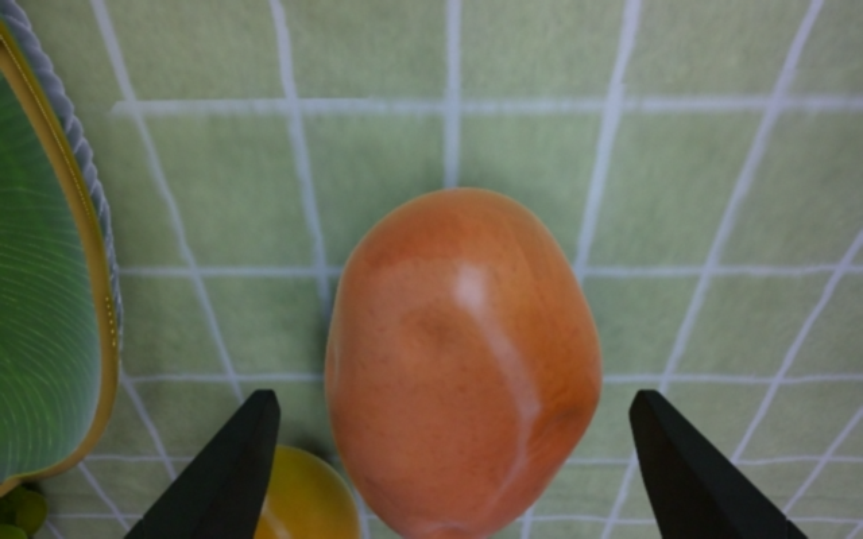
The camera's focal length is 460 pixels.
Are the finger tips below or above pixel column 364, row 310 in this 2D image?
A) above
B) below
B) below
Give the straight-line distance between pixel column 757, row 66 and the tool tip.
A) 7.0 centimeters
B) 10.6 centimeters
B) 10.6 centimeters
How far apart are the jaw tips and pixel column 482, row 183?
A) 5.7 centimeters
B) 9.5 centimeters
A) 5.7 centimeters
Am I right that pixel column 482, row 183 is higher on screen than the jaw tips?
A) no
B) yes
B) yes
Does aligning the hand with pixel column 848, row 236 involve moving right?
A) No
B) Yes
B) Yes
